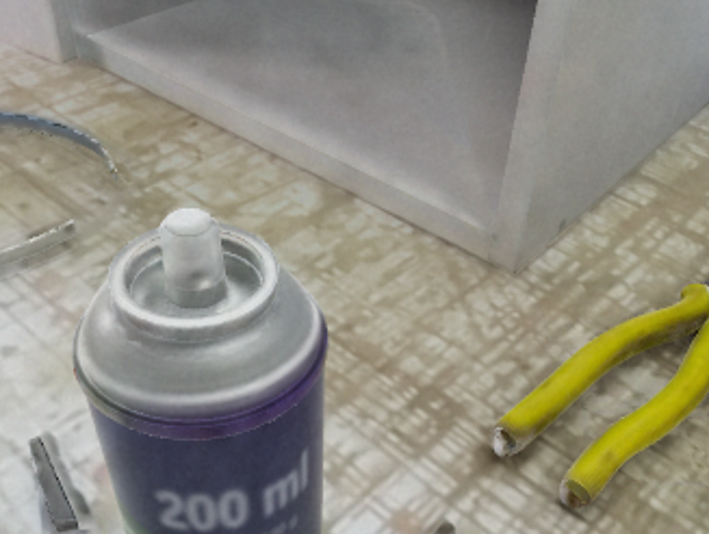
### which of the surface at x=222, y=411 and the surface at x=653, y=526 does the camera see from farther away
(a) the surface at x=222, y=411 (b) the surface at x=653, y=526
b

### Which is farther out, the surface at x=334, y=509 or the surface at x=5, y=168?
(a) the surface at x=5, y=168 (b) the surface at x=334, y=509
a

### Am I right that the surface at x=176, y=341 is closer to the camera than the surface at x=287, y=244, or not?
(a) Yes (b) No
a

